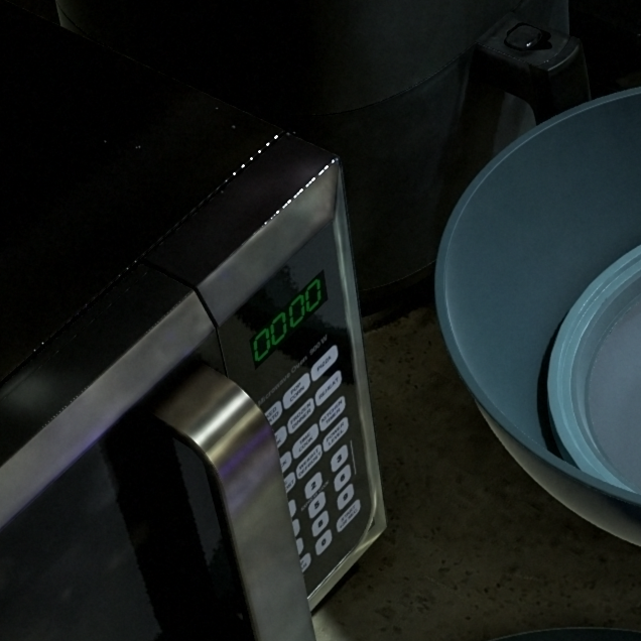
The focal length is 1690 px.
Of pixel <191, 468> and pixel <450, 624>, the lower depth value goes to pixel <191, 468>.
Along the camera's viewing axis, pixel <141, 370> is 25 inches out.
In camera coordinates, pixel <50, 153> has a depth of 28 inches.
